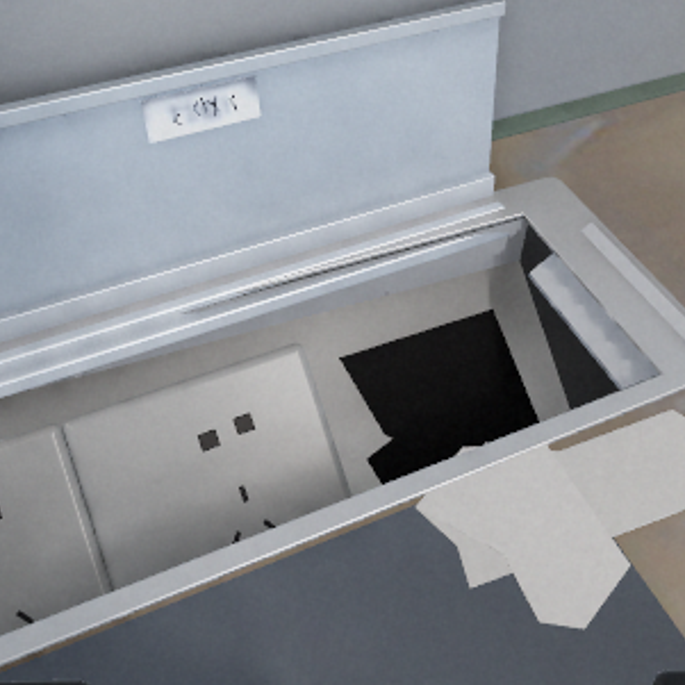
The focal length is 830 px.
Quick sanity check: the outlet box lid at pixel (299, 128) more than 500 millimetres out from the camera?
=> No.
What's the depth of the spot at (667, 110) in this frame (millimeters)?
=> 359
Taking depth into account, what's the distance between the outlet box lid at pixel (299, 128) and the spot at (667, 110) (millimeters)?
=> 184
